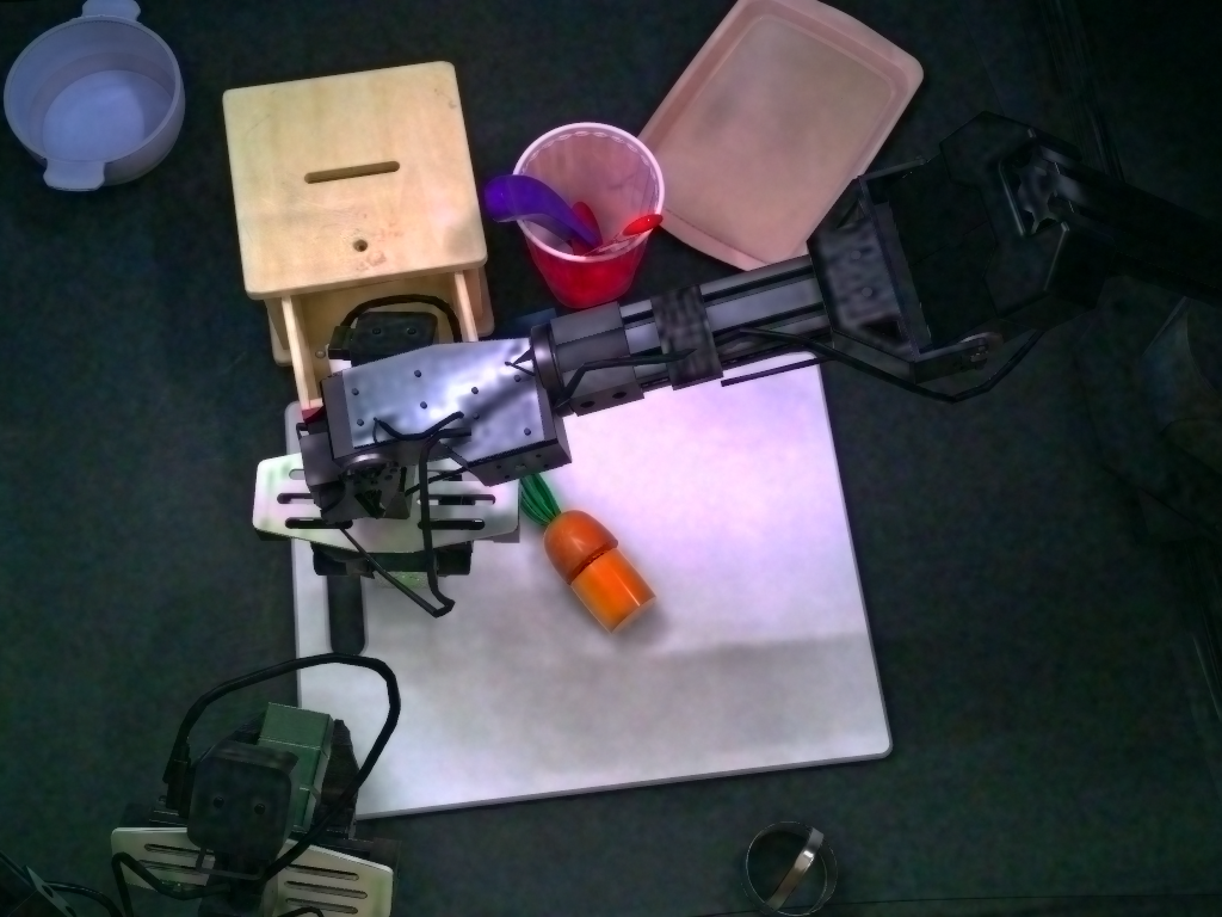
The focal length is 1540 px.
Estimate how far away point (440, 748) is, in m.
0.95
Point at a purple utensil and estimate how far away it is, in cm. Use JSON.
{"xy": [562, 222], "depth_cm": 99.1}
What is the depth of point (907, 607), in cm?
99.7
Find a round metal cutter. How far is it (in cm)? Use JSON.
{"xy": [831, 868], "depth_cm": 91.9}
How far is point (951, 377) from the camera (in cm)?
105.7
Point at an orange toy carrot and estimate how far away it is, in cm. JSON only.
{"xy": [571, 534], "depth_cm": 95.7}
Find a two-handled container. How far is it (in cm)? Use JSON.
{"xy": [121, 128], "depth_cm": 109.8}
